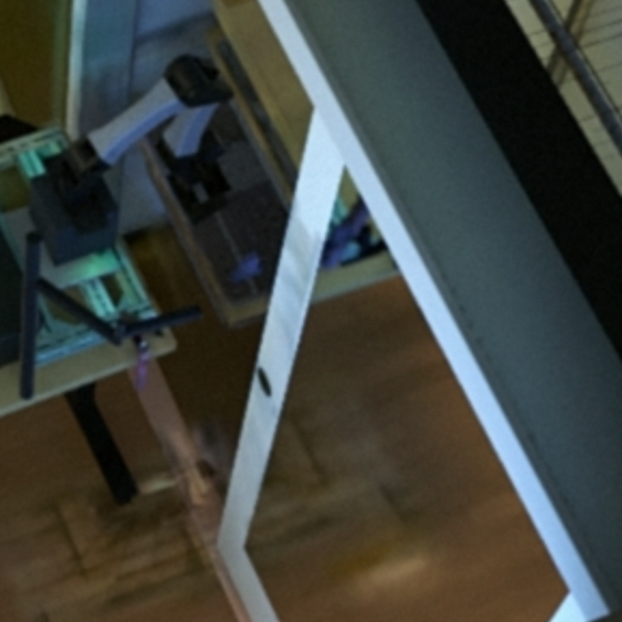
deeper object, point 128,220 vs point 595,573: Point 128,220.
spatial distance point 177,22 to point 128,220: 2.7ft.
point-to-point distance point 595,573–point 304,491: 4.5ft.
